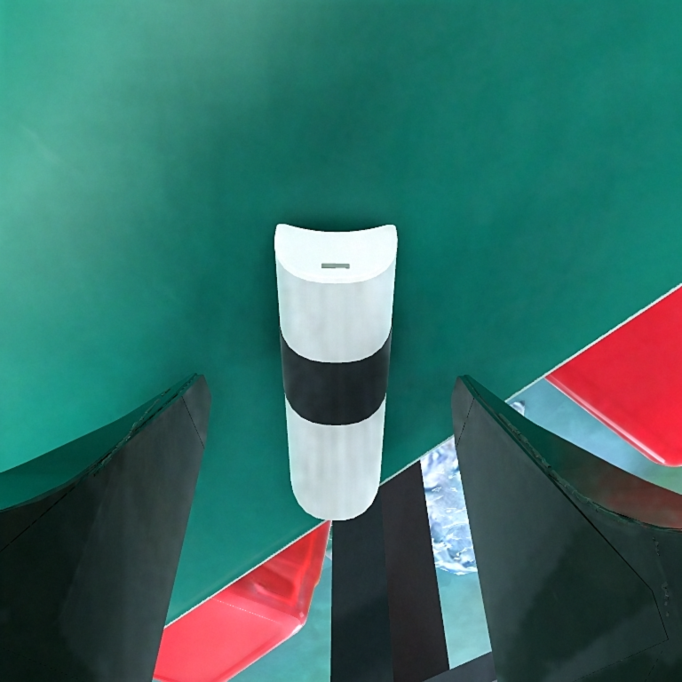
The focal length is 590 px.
Question: How far forward is point 36,363, measured from the fingertips along where the gripper points? Report lengths in inches. Return JSON.
Answer: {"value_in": 0.3}

Question: Is point 36,363 located on the left relative to the gripper in this image? Return JSON.
Answer: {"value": true}

Question: Relative to my gripper, is point 629,295 on the left or the right? Return JSON.
Answer: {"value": "right"}

Question: gap between jaw tips and point 247,126? Report lengths in inches. Return JSON.
Answer: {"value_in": 2.3}

